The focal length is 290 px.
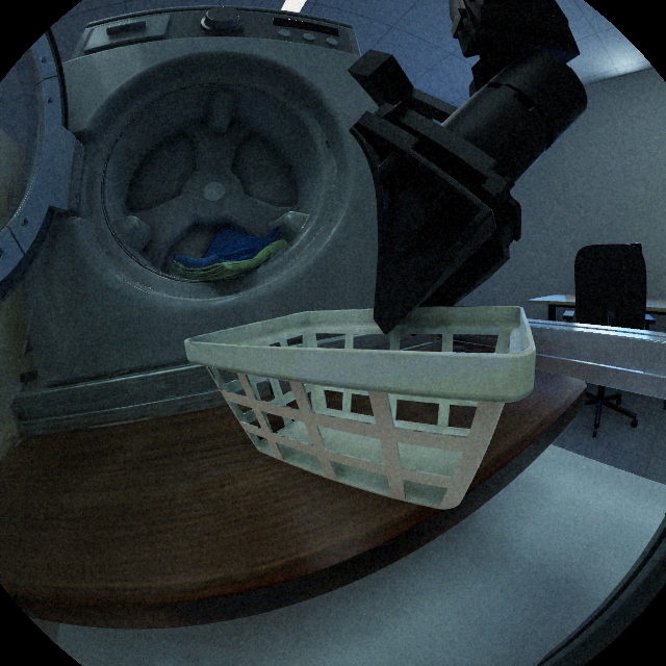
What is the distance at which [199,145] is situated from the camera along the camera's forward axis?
0.920ft

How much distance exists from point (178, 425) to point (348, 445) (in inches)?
5.00

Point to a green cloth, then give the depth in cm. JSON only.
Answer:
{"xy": [230, 267], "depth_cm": 22.3}

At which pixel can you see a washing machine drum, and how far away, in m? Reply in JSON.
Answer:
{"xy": [156, 189], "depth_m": 0.281}

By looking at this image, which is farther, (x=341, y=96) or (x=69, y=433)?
(x=341, y=96)

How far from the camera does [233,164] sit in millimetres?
317

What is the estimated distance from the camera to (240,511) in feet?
0.316

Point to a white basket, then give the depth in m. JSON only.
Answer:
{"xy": [476, 379], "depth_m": 0.056}

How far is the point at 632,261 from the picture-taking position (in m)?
0.873

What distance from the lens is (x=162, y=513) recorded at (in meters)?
0.090

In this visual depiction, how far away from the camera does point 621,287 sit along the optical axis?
96.3cm

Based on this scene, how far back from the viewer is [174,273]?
12.06 inches

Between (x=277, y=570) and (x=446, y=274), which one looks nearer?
(x=277, y=570)

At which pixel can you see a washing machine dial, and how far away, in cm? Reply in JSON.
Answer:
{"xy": [228, 26], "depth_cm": 17.6}

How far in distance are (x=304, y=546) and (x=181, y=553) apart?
45 mm

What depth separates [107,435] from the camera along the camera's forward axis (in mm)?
159

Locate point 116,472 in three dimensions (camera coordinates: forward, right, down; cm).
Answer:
(11.5, -12.1, 7.8)

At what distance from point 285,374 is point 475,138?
0.146m

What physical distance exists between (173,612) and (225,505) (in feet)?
0.177

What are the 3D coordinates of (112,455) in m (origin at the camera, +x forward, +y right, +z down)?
(0.133, -0.139, 0.077)

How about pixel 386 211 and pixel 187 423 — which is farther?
pixel 187 423
